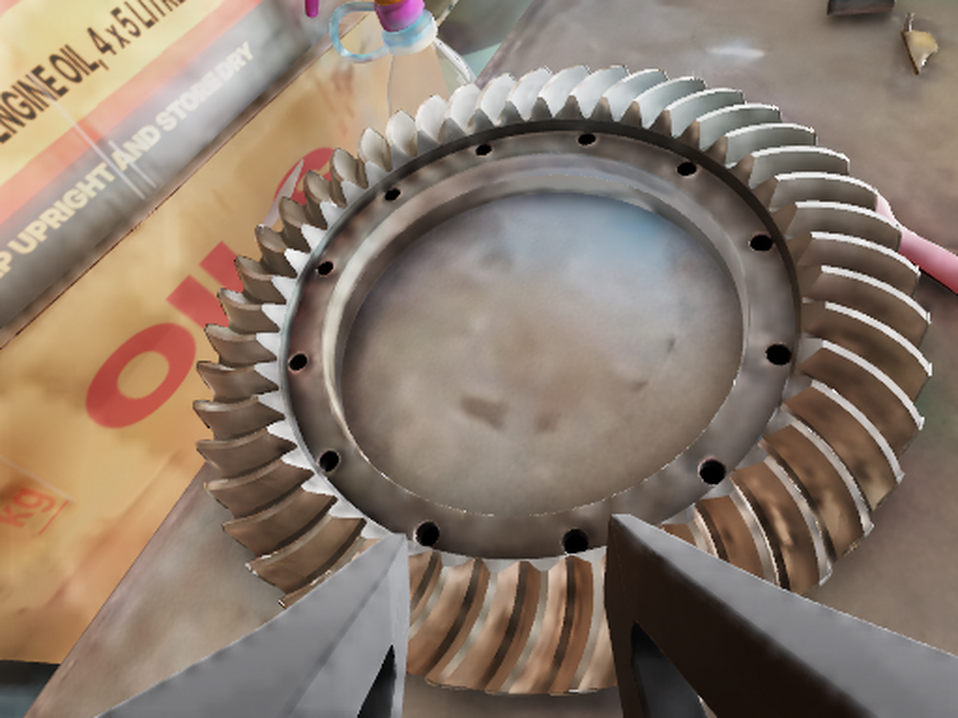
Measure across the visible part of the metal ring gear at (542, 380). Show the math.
Actual size ≈ 26.4 cm
Edges: (224, 530), (888, 218)
Size in pixels = √((888 − 224)² + (530 − 218)²) = 734 px
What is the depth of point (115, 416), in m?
0.459
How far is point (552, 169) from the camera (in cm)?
29.3
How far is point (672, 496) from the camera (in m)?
0.195
